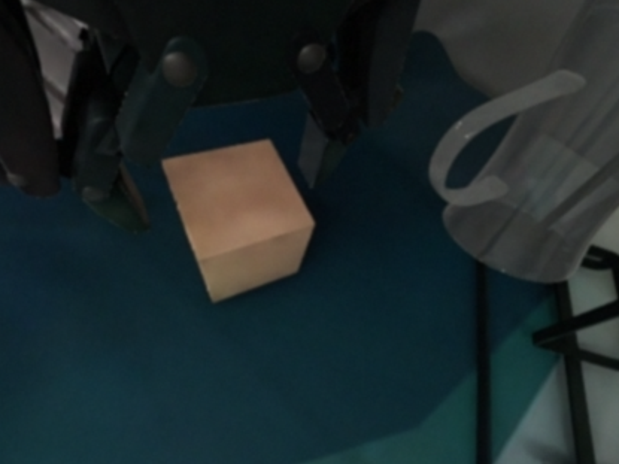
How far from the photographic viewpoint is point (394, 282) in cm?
21.1

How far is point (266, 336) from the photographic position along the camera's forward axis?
17.4 centimetres

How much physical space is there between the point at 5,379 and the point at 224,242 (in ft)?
0.45

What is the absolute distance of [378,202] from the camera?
0.25 m

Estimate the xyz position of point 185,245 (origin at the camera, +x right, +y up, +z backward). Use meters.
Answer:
(-0.084, -0.011, -0.196)

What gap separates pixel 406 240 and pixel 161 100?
197 mm

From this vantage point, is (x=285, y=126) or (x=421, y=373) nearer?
(x=421, y=373)

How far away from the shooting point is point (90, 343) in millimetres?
154

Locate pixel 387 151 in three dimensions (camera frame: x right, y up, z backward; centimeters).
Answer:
(6.9, 6.9, -28.1)

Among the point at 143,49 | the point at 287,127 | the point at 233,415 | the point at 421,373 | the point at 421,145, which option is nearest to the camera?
the point at 143,49

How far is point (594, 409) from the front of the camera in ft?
0.62

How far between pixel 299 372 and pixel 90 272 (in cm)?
14.1

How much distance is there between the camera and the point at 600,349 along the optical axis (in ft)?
0.70

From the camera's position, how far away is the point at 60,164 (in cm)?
9.7

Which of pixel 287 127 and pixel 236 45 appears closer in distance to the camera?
pixel 236 45

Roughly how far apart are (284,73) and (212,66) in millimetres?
19

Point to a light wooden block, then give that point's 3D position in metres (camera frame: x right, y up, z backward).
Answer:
[222, 194], at (-0.043, 0.017, -0.148)

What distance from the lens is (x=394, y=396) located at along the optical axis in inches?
6.65
